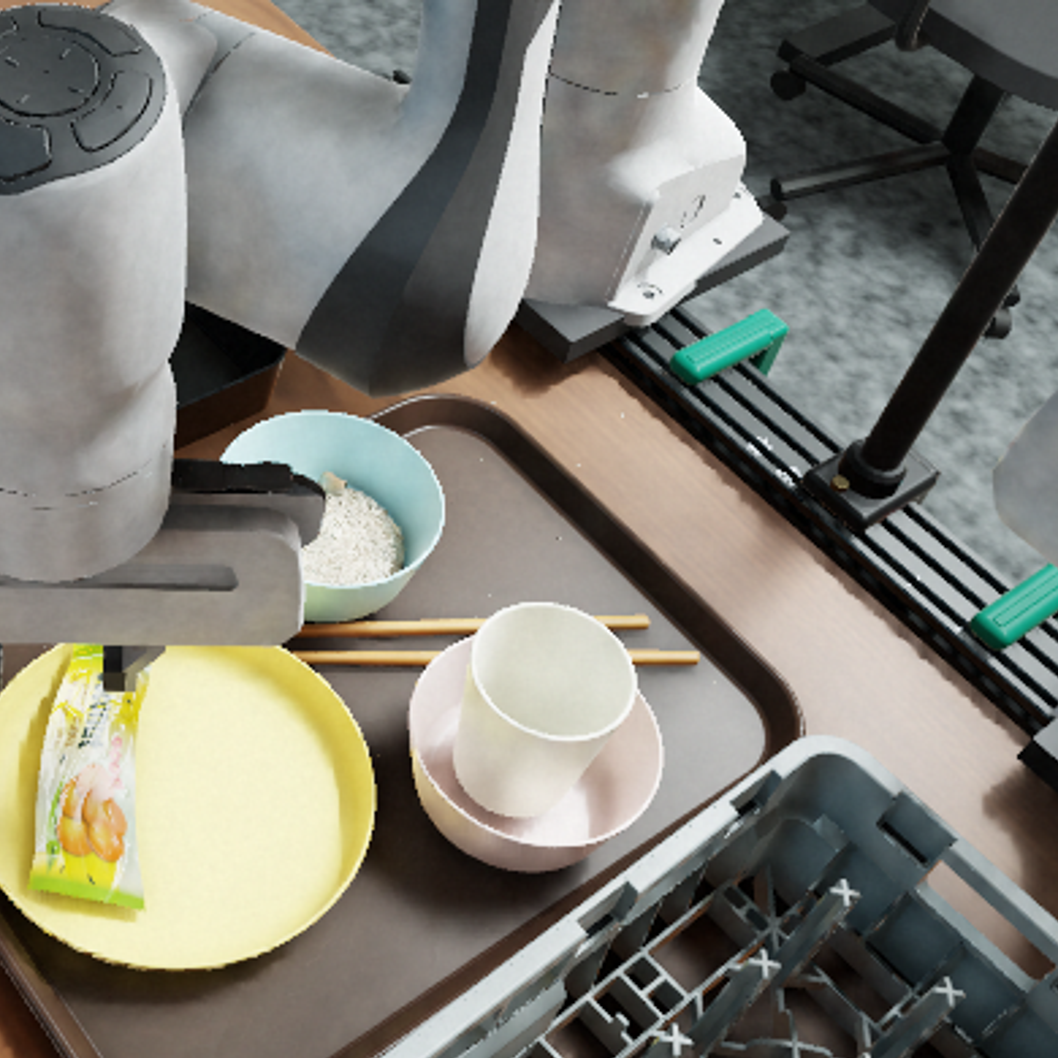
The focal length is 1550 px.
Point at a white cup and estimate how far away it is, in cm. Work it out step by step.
Location: (524, 668)
Edge pixels: (464, 787), (594, 618)
Apparent span = √((594 − 464)² + (787 − 618)²) = 213 px
True span ≈ 10.1 cm
Depth = focal length × true span ÷ apparent span = 1550 × 10.1 ÷ 213 = 73.5 cm
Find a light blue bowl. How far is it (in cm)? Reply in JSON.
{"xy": [421, 516], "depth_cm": 81.9}
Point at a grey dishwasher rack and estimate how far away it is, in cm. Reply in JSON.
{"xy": [812, 855], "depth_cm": 70.8}
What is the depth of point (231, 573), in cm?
59.6
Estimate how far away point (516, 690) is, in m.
0.75
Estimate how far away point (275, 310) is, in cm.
51.5
